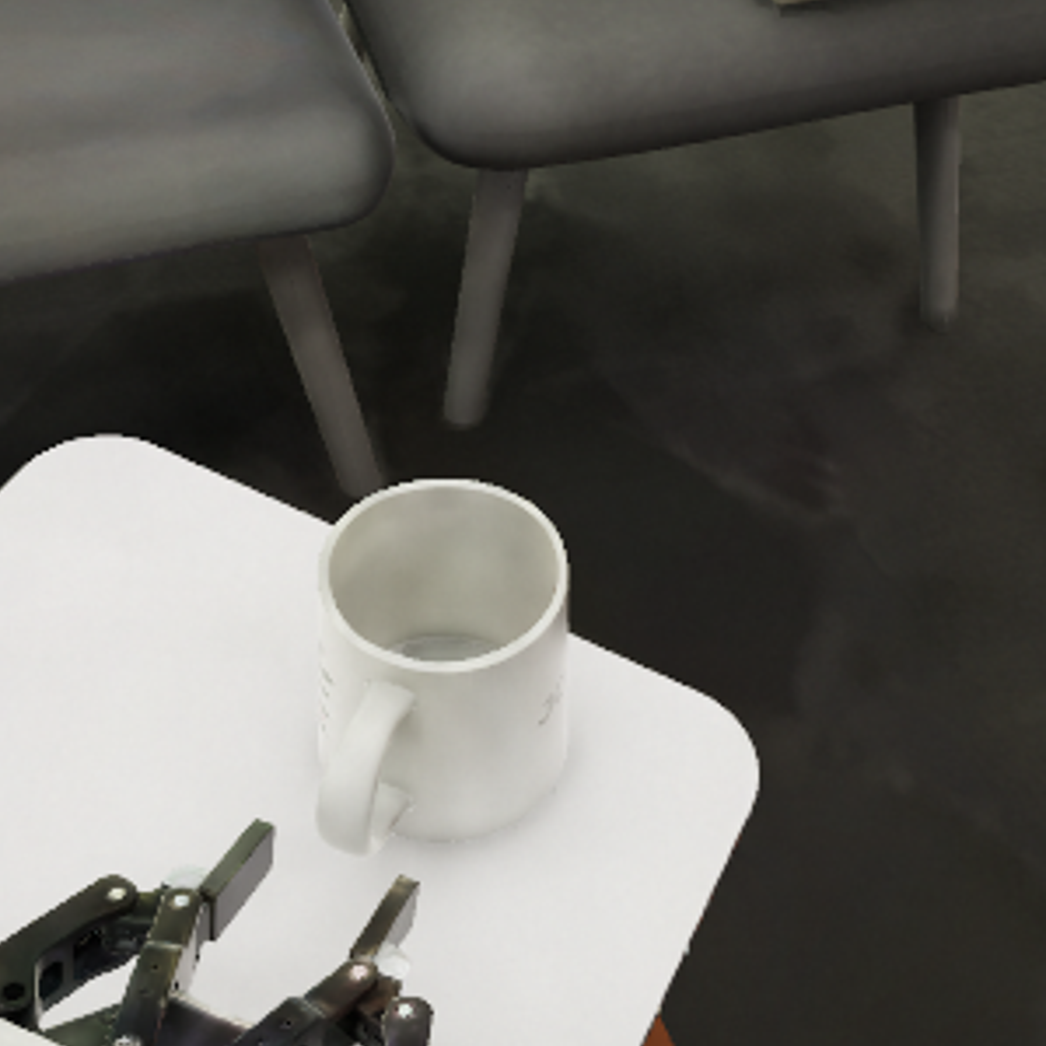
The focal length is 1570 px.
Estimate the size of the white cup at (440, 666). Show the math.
Physical size ≈ 13.7 cm
Edges: (440, 479), (440, 842)
Size in pixels = 842 - 479 = 363 px
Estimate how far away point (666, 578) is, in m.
1.51
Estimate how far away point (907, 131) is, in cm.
200.3
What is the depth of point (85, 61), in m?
1.18
